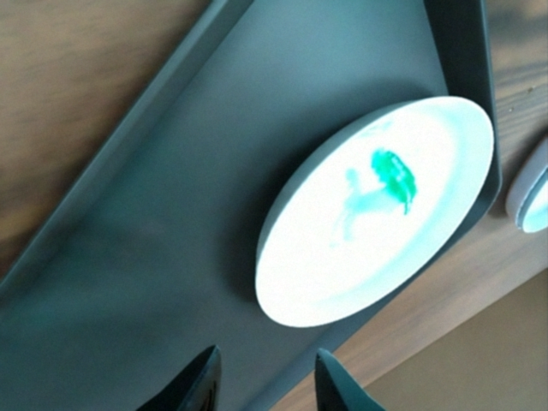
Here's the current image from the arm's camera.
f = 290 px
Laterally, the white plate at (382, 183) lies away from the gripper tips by 2.9 inches right.
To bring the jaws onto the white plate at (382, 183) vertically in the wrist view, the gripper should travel 2.1 inches up.
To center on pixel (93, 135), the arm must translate left.
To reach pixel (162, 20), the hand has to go left.
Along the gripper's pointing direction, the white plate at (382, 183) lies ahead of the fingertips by 3.6 inches.
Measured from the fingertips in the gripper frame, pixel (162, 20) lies 1.4 inches left, 4.9 inches up and 0.6 inches forward.
